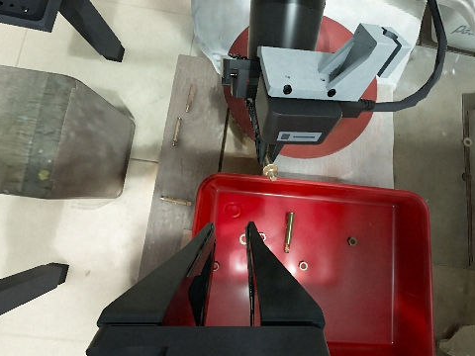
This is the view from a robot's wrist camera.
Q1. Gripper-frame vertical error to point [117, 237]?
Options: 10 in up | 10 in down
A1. 10 in down

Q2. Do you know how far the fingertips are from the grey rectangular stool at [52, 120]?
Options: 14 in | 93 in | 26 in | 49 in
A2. 14 in

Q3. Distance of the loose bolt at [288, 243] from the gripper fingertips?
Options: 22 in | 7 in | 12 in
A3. 7 in

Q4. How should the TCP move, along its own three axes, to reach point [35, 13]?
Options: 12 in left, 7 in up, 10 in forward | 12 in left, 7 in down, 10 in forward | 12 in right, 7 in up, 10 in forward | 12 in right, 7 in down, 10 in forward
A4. 12 in left, 7 in up, 10 in forward

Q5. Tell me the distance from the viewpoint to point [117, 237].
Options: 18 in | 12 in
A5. 18 in

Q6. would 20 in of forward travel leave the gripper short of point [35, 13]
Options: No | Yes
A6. No

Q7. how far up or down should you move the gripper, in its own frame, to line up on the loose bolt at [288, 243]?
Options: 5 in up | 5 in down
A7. 5 in down

